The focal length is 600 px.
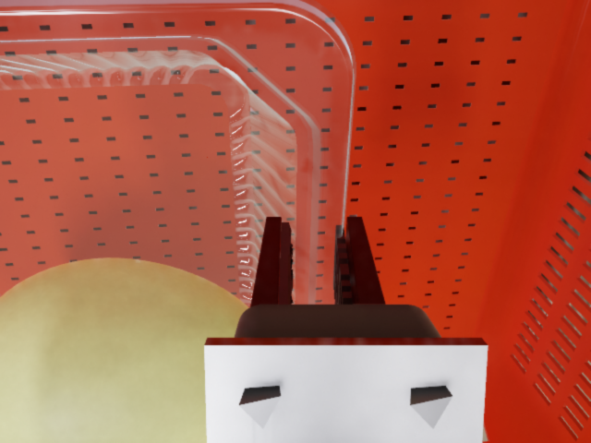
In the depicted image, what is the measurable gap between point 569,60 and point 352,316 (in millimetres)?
166

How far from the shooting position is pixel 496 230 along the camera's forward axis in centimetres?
23.9

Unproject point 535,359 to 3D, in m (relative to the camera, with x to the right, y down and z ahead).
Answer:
(0.101, 0.058, 0.254)

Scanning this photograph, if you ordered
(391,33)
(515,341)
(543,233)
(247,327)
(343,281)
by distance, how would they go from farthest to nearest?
(515,341) > (543,233) > (391,33) > (343,281) > (247,327)

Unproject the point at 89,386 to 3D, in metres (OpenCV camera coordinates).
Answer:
(-0.051, 0.041, 0.148)

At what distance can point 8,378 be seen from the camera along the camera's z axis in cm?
14.8

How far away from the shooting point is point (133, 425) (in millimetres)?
153

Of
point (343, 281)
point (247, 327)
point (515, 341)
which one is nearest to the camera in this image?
point (247, 327)

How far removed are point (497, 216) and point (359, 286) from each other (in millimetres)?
122

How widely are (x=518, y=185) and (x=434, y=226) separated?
35mm

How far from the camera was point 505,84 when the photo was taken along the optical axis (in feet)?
0.673

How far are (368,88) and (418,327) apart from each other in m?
0.140

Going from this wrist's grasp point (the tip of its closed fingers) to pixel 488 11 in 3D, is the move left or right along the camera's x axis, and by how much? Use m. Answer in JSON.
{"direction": "right", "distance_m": 0.054}

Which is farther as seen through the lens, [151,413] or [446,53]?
[446,53]

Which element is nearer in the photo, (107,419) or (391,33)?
(107,419)

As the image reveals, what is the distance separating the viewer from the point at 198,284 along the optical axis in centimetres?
17.8

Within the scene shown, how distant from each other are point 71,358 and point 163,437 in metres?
0.033

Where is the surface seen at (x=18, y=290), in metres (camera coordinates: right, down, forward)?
(-0.075, 0.019, 0.164)

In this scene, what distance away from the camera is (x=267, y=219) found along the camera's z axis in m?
0.154

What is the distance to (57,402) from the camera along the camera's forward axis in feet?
0.483

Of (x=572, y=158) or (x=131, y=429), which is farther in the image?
(x=572, y=158)

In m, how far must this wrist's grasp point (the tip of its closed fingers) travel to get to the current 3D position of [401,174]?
0.071

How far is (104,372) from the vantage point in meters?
0.150

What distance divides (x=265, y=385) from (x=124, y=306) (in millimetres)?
109

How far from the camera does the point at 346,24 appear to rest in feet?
0.594

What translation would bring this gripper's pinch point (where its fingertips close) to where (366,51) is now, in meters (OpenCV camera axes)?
(0.017, -0.061, 0.026)

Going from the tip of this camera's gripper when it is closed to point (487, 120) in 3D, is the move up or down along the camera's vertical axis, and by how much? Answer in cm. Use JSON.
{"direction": "up", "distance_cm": 4.3}
